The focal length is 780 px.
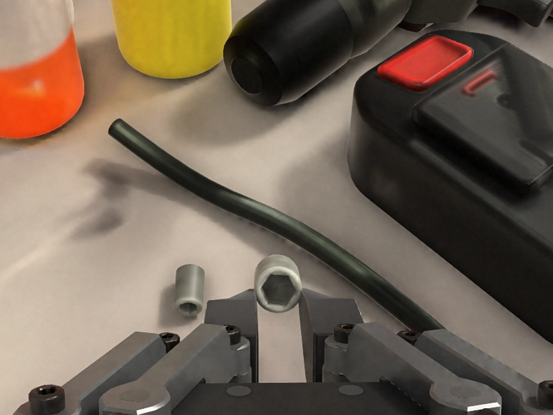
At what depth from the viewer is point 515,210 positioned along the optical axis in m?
0.24

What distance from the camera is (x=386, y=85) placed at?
0.28m

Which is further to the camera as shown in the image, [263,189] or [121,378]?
[263,189]

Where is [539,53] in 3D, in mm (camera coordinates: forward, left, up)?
(345, -115, 67)

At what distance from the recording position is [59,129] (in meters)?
0.31

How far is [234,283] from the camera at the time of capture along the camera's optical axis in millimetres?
260

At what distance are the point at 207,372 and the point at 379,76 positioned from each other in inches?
6.32

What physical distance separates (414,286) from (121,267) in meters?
0.10

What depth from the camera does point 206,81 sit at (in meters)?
0.33

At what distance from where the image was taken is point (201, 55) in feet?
1.06

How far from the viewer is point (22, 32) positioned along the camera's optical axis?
26.9 cm

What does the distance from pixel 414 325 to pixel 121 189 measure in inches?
4.64

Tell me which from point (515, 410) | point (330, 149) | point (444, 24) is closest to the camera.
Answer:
point (515, 410)

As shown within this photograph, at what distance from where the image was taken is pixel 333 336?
0.17 meters

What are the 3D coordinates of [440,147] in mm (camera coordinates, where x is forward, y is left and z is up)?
(254, -53, 19)

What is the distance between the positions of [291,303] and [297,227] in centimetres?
4.4

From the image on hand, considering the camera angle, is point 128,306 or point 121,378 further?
point 128,306
